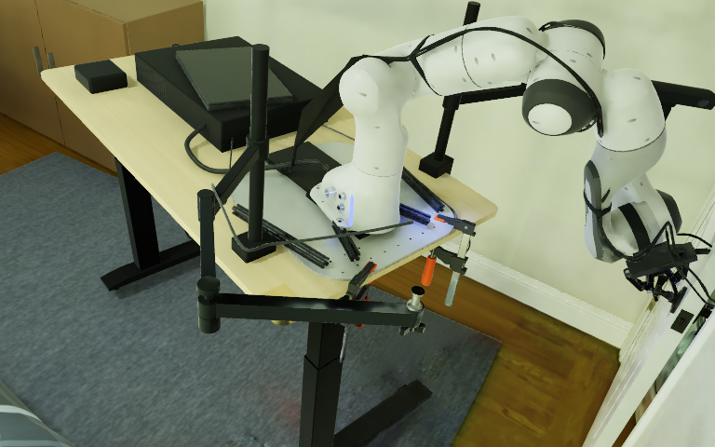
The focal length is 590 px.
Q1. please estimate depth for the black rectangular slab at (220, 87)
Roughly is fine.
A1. Maybe 1.6 m.

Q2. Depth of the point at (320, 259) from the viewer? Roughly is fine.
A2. Looks like 1.2 m.

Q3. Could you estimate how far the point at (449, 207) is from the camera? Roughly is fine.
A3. It's 1.5 m away.

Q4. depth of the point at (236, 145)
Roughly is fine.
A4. Looks like 1.5 m.

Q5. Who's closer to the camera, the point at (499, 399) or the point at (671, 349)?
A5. The point at (671, 349) is nearer.

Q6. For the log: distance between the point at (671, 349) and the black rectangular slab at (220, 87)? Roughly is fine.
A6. Estimated: 1.3 m.

